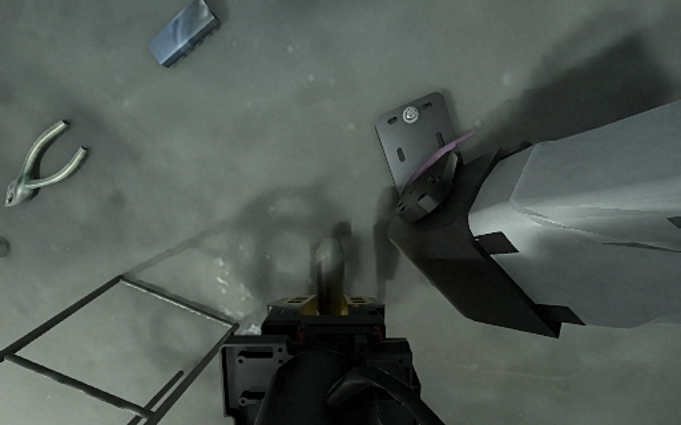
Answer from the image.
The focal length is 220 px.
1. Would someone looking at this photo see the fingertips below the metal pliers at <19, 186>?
Yes.
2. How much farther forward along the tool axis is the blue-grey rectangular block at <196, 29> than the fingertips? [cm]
4.6 cm along the approach axis.
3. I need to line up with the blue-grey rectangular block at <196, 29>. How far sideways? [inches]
Looks like 5.5 in left.
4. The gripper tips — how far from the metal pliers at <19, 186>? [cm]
43.7 cm away.
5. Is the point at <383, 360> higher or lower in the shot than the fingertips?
In the shot, the point at <383, 360> appears lower than the fingertips.
